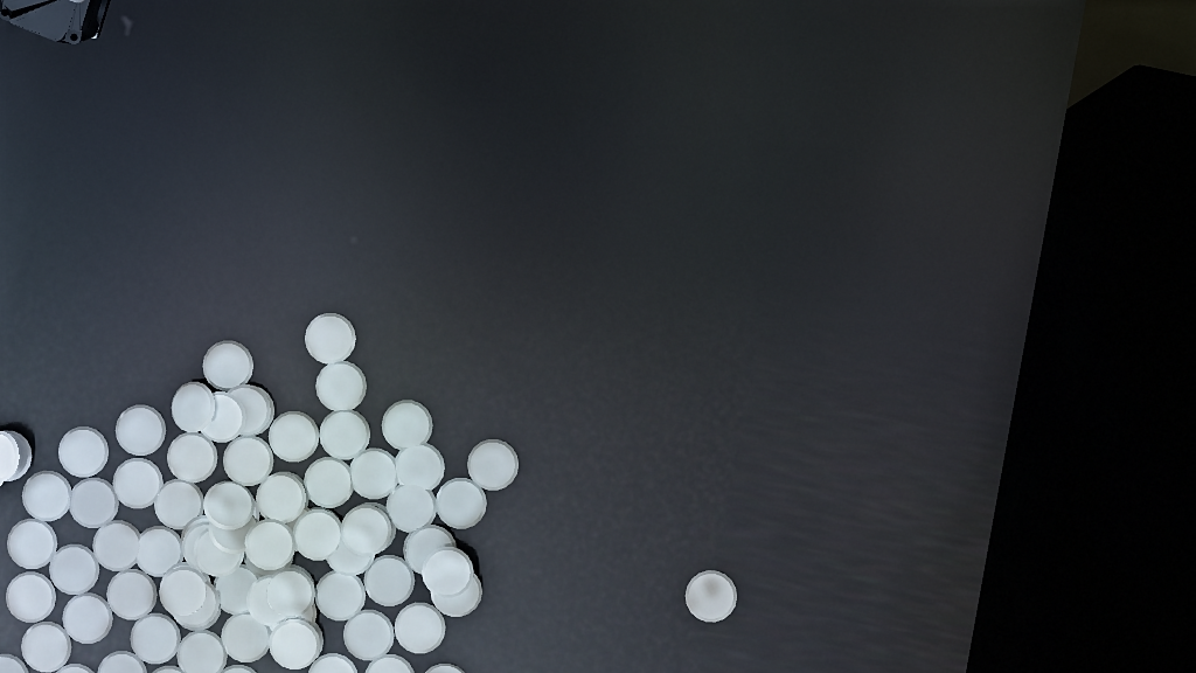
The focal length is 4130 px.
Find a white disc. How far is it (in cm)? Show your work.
Pixel: (88, 615)
Endpoints: (70, 600), (104, 635)
Apparent span = sqrt((104 - 70)^2 + (635 - 600)^2) = 49 px
True span: about 1.5 cm
Distance from the camera = focal length * true span / apparent span = 4130 * 1.5 / 49 = 126.4 cm
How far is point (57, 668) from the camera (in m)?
1.288
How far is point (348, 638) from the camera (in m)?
1.279
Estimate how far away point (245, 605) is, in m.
1.282
